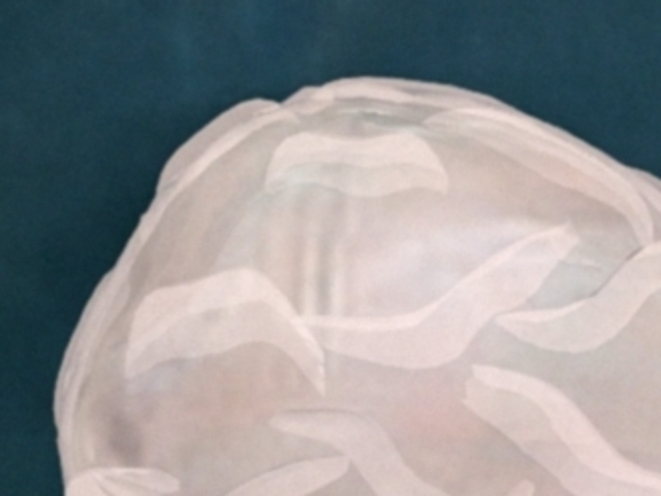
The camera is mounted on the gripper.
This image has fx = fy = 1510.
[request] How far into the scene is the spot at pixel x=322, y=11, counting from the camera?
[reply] 30.1 centimetres
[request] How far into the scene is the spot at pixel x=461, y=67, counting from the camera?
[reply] 30.3 centimetres
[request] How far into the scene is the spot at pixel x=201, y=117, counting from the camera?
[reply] 30.7 centimetres
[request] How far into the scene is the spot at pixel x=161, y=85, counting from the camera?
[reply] 30.6 centimetres
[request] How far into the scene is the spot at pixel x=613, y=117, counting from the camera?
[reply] 30.4 centimetres
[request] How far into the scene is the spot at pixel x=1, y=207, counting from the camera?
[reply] 31.3 centimetres
